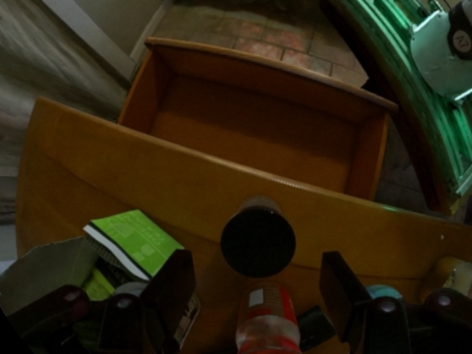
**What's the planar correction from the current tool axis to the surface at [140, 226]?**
0.113 m left, 0.021 m down

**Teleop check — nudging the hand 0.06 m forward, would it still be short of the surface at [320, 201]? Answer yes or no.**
Yes

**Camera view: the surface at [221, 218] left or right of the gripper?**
Left

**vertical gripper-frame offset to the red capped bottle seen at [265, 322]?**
0.076 m down

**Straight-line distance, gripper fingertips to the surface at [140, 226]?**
0.140 m

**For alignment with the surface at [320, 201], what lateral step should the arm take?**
0.062 m right

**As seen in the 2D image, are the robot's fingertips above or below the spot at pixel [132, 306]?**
Above

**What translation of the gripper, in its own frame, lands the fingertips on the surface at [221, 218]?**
0.039 m left, 0.018 m down, 0.113 m forward

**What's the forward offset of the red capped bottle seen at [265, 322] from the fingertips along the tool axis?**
0.031 m

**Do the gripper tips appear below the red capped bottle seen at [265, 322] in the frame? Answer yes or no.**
No

